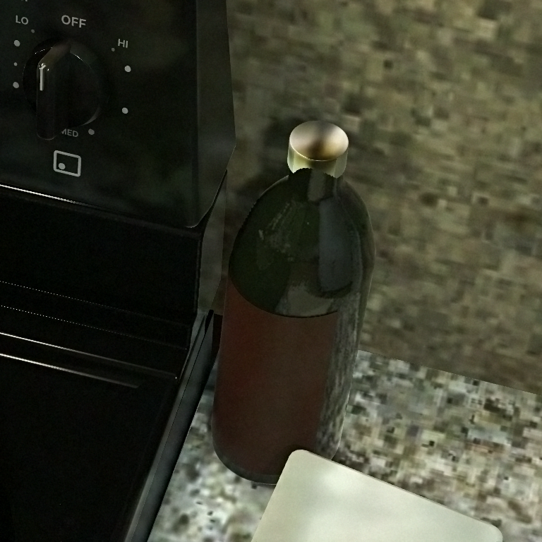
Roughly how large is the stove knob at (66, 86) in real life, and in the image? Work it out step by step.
Real size ~ 4.9 cm
Endpoints: (51, 37), (79, 126)
Apparent size = sqrt((79 - 51)**2 + (126 - 37)**2) = 93 px
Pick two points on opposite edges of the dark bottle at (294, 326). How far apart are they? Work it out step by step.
Real size ~ 8.1 cm
Endpoints: (223, 312), (360, 339)
Apparent size = sqrt((360 - 223)**2 + (339 - 312)**2) = 140 px
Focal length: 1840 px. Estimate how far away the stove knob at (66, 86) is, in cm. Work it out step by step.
Depth = focal length * real size / apparent size = 1840 * 4.9 / 93 = 96.9 cm
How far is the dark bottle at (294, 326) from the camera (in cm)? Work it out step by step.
Depth = focal length * real size / apparent size = 1840 * 8.1 / 140 = 106.5 cm
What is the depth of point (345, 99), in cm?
104.0
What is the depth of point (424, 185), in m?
1.07
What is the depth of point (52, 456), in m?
1.06
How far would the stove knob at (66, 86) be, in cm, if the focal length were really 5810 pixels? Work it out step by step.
Depth = focal length * real size / apparent size = 5810 * 4.9 / 93 = 306.1 cm
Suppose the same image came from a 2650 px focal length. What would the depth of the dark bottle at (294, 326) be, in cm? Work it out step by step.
Depth = focal length * real size / apparent size = 2650 * 8.1 / 140 = 153.3 cm
